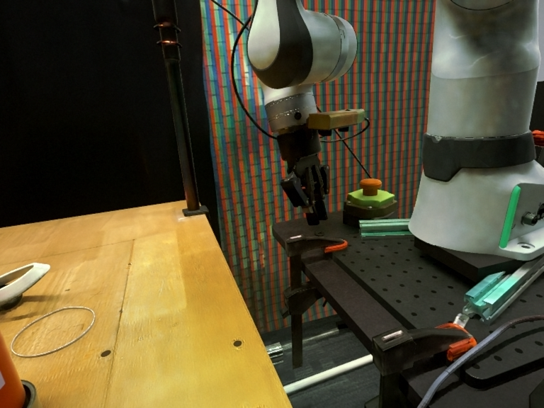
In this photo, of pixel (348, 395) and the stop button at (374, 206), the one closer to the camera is the stop button at (374, 206).
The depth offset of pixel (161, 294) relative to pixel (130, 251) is -0.129 m.
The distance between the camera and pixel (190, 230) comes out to 0.611 m.
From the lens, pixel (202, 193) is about 1.016 m away.
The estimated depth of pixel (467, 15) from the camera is 0.375 m.
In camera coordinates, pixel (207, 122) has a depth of 0.961 m.
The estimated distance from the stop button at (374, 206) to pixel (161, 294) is 0.391 m.
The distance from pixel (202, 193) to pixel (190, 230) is 0.419 m.
